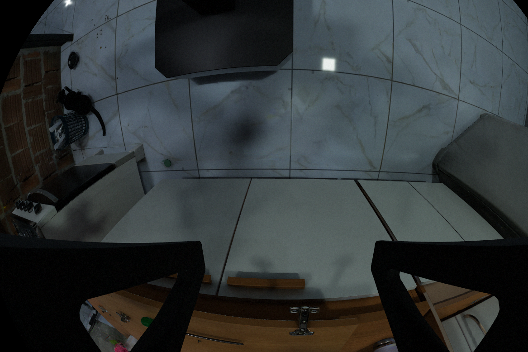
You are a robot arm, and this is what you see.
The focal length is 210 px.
In end-effector terms, how much left/right and up/down until the tool tip points at the point at <263, 336> (inches)? Answer in a sentence.

It needs 1.6 inches to the left and 11.6 inches down.

How far off is the point at <322, 303> from the hand's fingertips (inches)? Answer in a sentence.

The gap is 17.1 inches.

How far across, left or right, is the point at <347, 335> from the jaws (inches)? Reply in plain English.

4.9 inches to the right to line up with the point at <347, 335>.

Is the point at <263, 336> still farther away than 4 inches along the line the tool tip is pointing? Return a boolean.

True

How much more forward travel do the fingers need to be level with the point at <347, 335> (inches)? Tell me briefly.

7.6 inches or so.

